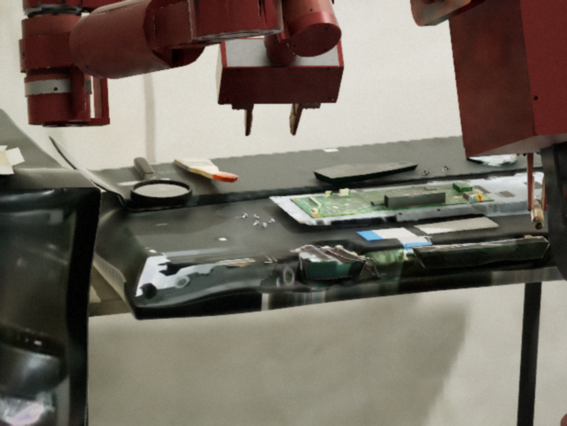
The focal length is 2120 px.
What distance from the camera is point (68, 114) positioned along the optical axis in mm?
2168

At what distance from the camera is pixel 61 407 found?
234.1cm

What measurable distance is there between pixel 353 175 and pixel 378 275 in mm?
259

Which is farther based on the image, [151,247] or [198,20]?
[151,247]

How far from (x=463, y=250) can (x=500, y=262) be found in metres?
0.059

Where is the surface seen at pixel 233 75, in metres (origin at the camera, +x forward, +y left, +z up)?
(2.443, 0.058, 0.158)

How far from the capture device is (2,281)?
7.444 ft

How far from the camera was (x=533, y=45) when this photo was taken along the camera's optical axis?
75.64 inches

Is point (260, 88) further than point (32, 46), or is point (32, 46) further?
point (260, 88)

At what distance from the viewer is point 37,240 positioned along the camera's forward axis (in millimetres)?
2275

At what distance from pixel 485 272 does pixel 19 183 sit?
1.831ft

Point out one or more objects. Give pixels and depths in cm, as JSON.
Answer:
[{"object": "cream paint brush", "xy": [208, 166], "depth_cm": 267.4}, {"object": "black magnifying glass", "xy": [156, 185], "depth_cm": 261.1}, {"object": "green circuit board", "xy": [325, 209], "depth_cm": 254.1}]

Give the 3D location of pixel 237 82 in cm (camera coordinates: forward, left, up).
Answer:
(245.4, 5.3, 15.1)

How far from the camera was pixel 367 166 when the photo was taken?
2.704 meters

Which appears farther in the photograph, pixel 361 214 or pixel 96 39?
pixel 361 214

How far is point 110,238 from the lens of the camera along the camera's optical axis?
2.518 meters

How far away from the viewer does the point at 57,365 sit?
2.328 metres

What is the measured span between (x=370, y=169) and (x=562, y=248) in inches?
26.97
